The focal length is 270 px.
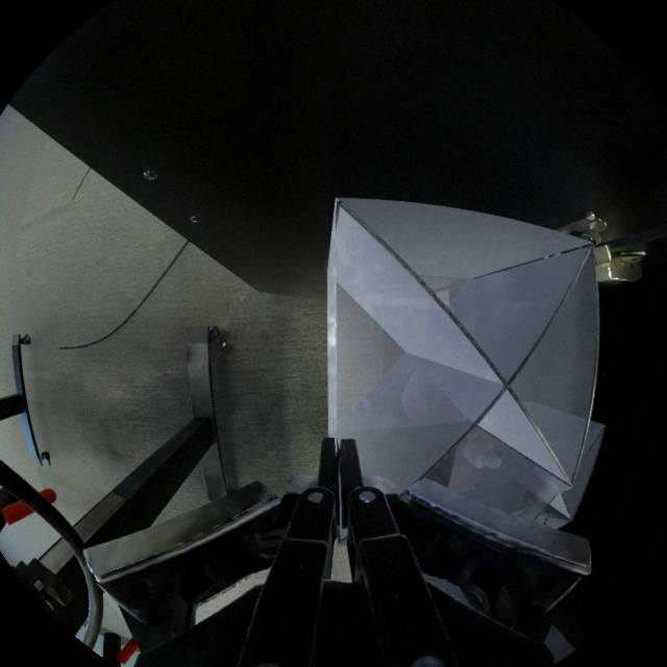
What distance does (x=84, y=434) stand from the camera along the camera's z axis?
748 millimetres

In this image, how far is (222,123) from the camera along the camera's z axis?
3.15 inches

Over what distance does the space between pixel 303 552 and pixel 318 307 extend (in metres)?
0.780

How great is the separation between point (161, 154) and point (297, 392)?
0.769m

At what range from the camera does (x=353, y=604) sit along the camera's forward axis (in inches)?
1.51

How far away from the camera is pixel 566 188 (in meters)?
0.078

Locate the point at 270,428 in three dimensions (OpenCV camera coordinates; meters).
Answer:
(-0.198, 0.300, 0.813)

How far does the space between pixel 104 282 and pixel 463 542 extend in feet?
3.757

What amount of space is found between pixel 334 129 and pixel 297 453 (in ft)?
2.884

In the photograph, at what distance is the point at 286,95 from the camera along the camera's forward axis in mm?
66

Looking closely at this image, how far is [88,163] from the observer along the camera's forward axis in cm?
8.7

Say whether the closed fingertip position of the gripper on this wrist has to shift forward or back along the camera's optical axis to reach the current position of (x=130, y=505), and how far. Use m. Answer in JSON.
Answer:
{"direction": "forward", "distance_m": 0.161}

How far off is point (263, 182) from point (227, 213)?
0.061 m

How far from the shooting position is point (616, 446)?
0.401 meters

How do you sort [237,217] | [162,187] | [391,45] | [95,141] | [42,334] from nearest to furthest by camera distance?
[391,45] → [95,141] → [162,187] → [237,217] → [42,334]

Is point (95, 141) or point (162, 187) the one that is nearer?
point (95, 141)

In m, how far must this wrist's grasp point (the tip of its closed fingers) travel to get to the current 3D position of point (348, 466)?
0.026

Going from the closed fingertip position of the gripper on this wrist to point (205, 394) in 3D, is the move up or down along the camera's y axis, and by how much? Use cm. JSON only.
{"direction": "down", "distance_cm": 11.4}

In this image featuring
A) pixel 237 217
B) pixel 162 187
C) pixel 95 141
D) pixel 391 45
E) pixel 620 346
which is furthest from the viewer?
pixel 620 346

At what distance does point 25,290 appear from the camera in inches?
27.38

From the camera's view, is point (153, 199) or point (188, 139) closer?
point (188, 139)

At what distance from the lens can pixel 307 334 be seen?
2.677 ft

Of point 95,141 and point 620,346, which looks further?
point 620,346

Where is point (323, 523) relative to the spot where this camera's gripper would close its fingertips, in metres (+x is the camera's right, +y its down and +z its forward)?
(-0.005, -0.006, -0.058)

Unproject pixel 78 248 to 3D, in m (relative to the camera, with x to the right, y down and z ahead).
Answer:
(-1.031, -0.344, 0.731)

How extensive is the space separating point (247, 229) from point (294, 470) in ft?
2.672

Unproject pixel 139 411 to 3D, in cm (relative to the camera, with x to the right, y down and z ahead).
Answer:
(-68.5, 27.4, 77.3)
